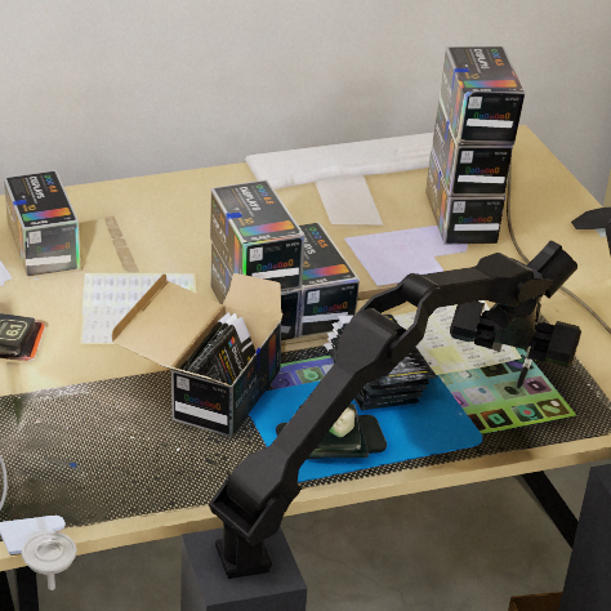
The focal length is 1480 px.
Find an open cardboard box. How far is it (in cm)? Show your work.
Location: (166, 308)
Edges: (145, 292), (270, 383)
Apparent size = √((270 − 145)² + (383 − 292)²) = 155 px
Physical size ≈ 24.3 cm
Distance from the camera = focal length × physical size ÷ apparent size = 1480 × 24.3 ÷ 155 = 232.0 cm
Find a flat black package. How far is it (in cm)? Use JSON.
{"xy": [19, 328], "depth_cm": 244.0}
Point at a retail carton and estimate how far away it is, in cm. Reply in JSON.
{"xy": [494, 164], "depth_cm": 256.2}
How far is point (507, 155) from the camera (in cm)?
255.1
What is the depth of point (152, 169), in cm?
300.5
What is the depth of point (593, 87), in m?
3.14
